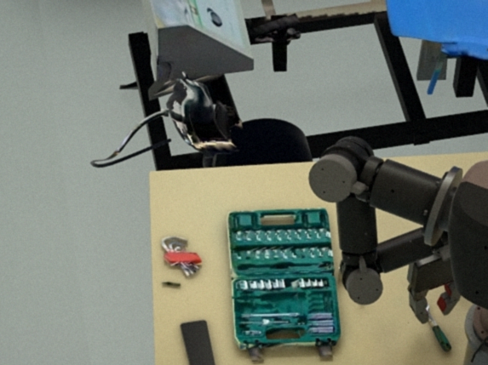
Give the depth of the green handled ratchet at (439, 335) relative to the camera. Answer in metres. Just the number. 4.38
Let's figure out how wide the green open tool case at (251, 259) is. Answer in metres. Just the number. 0.25
Say the depth of the green open tool case at (251, 259). Answer in metres. Just the number. 4.49
